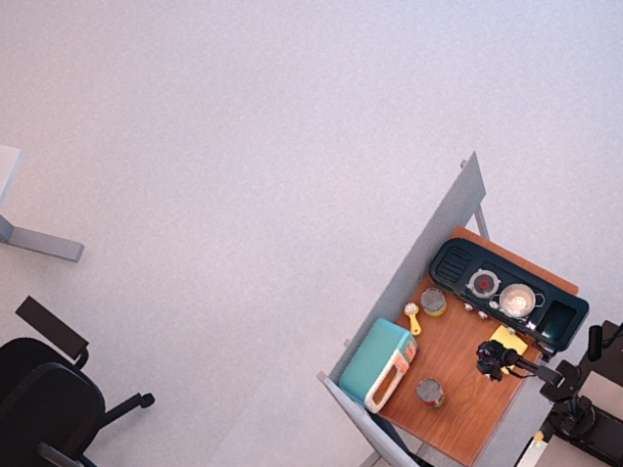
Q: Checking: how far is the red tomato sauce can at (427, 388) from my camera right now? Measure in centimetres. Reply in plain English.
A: The red tomato sauce can at (427, 388) sits about 359 centimeters away.
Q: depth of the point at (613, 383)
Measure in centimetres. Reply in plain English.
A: Its depth is about 355 centimeters.
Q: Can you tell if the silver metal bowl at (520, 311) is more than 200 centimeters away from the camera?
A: Yes.
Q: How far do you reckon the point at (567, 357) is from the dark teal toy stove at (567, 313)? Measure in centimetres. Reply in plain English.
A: The distance is about 74 centimeters.
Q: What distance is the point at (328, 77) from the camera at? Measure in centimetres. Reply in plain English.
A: Maybe 495 centimeters.
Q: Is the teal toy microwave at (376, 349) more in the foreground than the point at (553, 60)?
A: Yes.
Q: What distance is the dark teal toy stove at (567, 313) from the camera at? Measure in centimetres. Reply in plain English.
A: Close to 364 centimeters.
